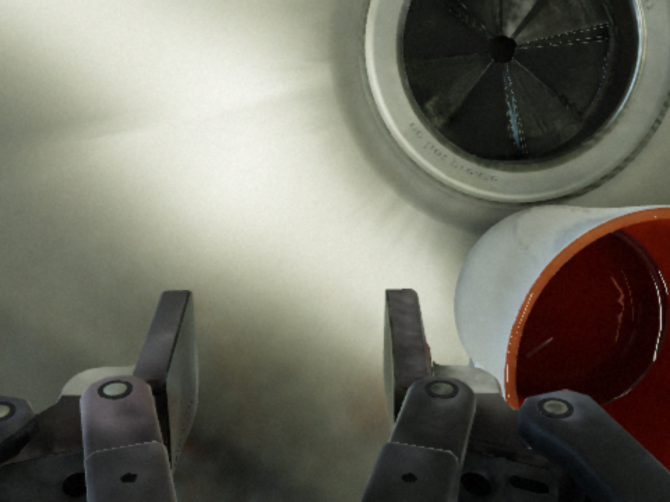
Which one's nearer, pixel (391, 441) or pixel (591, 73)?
pixel (391, 441)
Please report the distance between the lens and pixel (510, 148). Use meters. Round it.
0.40 meters
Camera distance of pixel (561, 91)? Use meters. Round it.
0.40 meters
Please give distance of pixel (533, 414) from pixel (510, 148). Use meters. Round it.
0.25 meters
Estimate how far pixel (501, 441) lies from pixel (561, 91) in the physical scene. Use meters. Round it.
0.26 meters
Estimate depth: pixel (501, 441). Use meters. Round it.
0.17 meters
